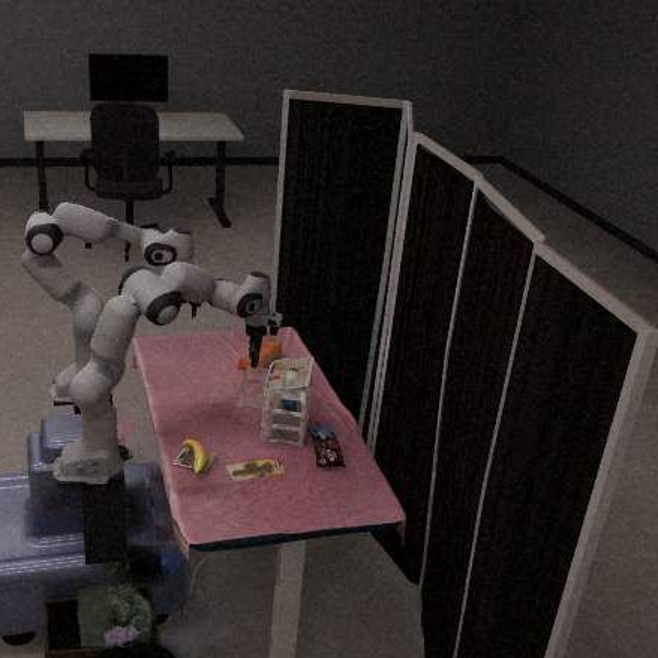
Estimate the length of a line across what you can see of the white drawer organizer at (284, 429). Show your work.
True span ≈ 30.4 cm
Edge pixels: (269, 441), (277, 359)
Apparent span = √((277 - 269)² + (441 - 359)²) = 82 px
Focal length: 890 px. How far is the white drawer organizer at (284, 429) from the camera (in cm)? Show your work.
Distance from the camera = focal length · true span / apparent span = 890 · 30.4 / 82 = 330.0 cm
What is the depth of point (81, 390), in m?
2.663
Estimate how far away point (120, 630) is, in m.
2.861
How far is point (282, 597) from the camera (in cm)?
291.3
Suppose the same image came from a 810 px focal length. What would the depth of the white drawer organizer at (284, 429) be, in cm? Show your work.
Distance from the camera = focal length · true span / apparent span = 810 · 30.4 / 82 = 300.3 cm
